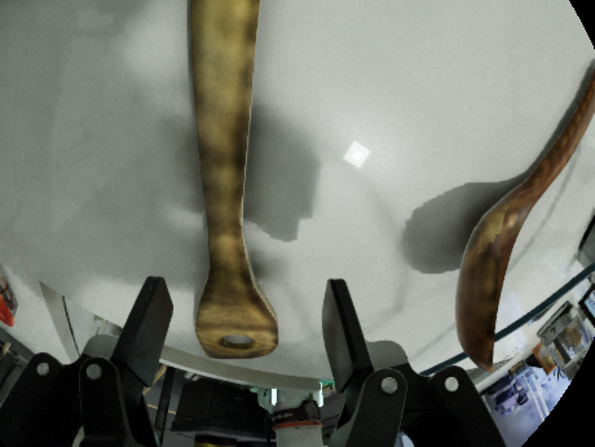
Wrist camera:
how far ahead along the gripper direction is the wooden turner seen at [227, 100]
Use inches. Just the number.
0.6
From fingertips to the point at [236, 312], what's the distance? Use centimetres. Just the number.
5.1
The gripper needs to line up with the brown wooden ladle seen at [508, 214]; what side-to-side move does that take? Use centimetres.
right by 16.9
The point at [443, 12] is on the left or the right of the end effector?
right
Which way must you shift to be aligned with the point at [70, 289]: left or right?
left
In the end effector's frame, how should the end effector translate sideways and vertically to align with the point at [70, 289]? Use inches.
left by 5.9 and down by 2.4
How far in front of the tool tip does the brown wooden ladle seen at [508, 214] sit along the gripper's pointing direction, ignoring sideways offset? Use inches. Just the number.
0.9
